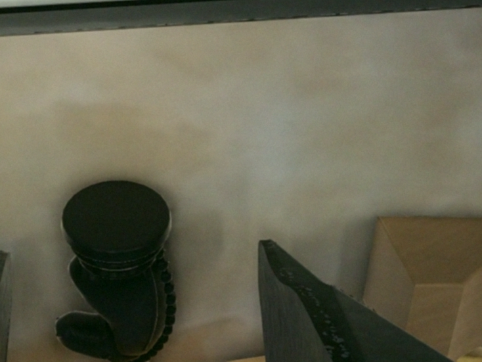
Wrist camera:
<question>How far apart sideways are the gripper tips and the spot at [391, 211], and in what direction, in millimetres?</question>
<answer>right: 55</answer>
<question>how far left-right is the spot at [368, 245] relative to the hand
I need it in millimetres.</question>
<answer>right: 51</answer>
<question>State whether the spot at [38, 303] appears left or right of the gripper.</question>
<answer>left</answer>
<question>How far in front of the tool tip does the spot at [391, 211] sit along the gripper's axis, ignoring sideways offset, in millimetres? Leave out the unit.</question>
<answer>12</answer>
